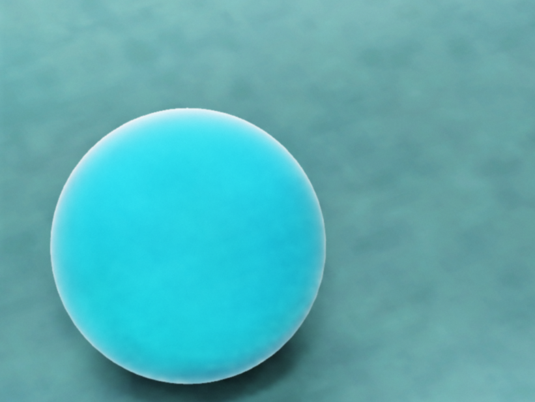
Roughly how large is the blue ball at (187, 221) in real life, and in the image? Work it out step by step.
True span ≈ 6.3 cm
Edge pixels: (187, 108), (187, 383)
Span in pixels = 383 - 108 = 275 px
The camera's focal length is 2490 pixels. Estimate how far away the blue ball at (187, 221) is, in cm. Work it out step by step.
Depth = focal length · true span / span in pixels = 2490 · 6.3 / 275 = 57.0 cm
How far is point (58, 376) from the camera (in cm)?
59.5
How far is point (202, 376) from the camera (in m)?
0.57
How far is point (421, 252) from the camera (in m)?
0.63
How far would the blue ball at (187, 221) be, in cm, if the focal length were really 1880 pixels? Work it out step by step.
Depth = focal length · true span / span in pixels = 1880 · 6.3 / 275 = 43.1 cm
